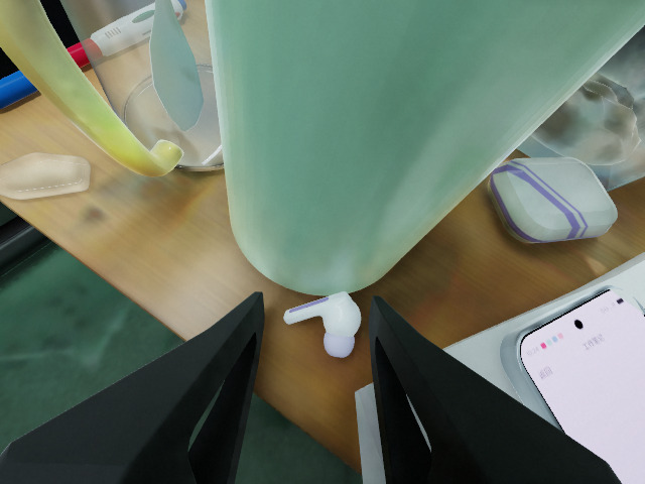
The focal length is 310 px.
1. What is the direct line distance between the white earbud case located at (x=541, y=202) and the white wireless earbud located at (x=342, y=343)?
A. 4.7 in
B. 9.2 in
A
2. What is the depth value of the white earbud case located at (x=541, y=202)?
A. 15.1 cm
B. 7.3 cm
A
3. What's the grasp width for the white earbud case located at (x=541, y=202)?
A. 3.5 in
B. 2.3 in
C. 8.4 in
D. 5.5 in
B
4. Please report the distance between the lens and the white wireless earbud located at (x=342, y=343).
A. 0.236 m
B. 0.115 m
B
